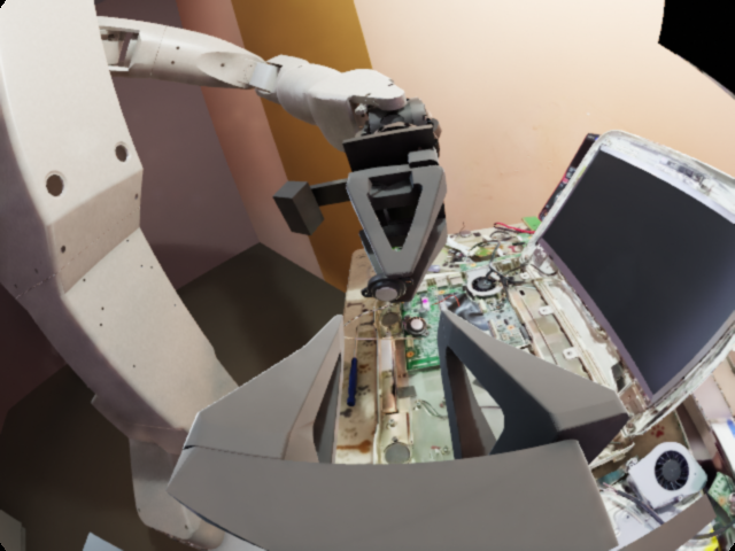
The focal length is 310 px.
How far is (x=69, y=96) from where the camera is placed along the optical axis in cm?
19.9

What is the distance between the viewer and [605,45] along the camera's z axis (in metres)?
0.308

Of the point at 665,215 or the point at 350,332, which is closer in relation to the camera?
the point at 665,215

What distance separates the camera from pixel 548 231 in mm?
319

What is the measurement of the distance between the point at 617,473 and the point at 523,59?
2.094ft

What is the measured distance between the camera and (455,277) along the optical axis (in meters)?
0.377

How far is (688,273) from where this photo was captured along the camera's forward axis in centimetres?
14.3

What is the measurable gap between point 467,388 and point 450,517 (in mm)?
69

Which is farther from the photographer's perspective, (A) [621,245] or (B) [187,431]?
(B) [187,431]

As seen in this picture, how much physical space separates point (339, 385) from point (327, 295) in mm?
1673

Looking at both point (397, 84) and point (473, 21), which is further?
point (397, 84)

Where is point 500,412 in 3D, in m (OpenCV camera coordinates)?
(0.111, 0.115, 0.229)

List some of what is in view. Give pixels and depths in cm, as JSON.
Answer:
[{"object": "grey laptop fan", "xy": [647, 479], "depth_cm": 11.7}, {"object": "screwdriver", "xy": [354, 365], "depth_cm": 31.4}]

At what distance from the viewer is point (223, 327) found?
1.744 m

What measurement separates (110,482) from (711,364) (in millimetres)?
1875

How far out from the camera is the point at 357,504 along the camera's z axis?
0.036 meters

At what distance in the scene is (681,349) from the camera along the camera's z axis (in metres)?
0.134

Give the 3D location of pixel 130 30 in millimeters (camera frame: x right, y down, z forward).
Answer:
(-419, -433, 315)
